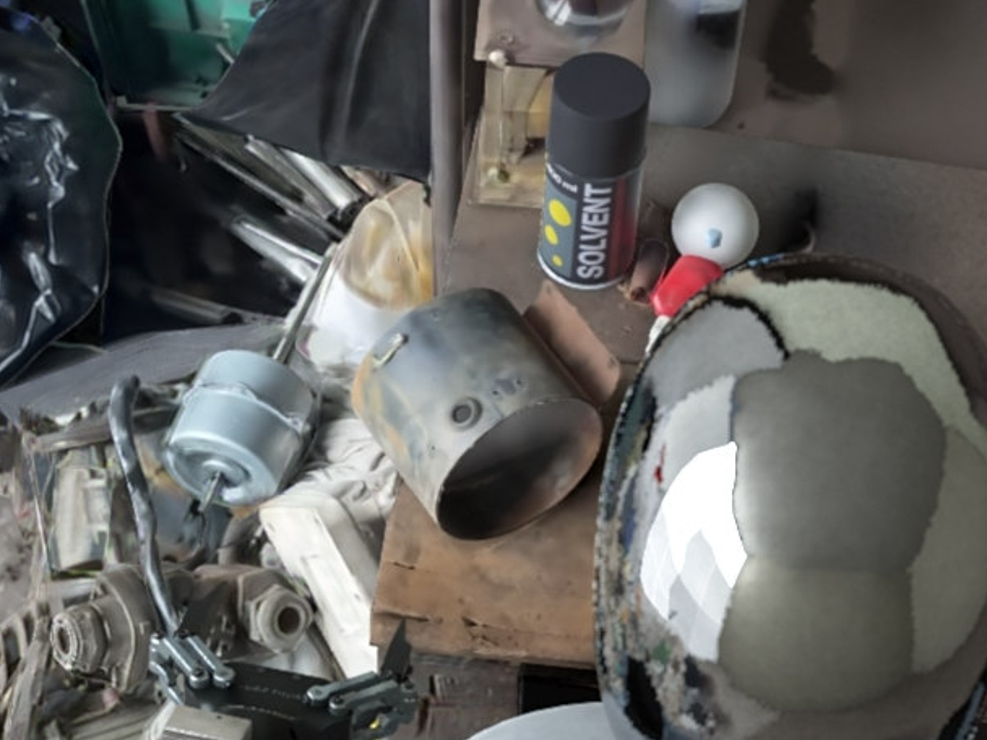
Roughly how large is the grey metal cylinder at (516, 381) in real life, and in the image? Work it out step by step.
Real size ~ 15.0 cm
Edges: (398, 470), (590, 327)
Size in pixels = sqrt((590 - 398)**2 + (470 - 327)**2) = 239 px
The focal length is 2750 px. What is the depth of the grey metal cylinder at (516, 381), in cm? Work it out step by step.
Depth = focal length * real size / size in pixels = 2750 * 15.0 / 239 = 172.6 cm
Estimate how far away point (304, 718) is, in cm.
147.5
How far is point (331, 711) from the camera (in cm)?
148.0
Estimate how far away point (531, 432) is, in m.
1.775
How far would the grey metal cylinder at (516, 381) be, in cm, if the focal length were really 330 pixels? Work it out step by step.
Depth = focal length * real size / size in pixels = 330 * 15.0 / 239 = 20.7 cm
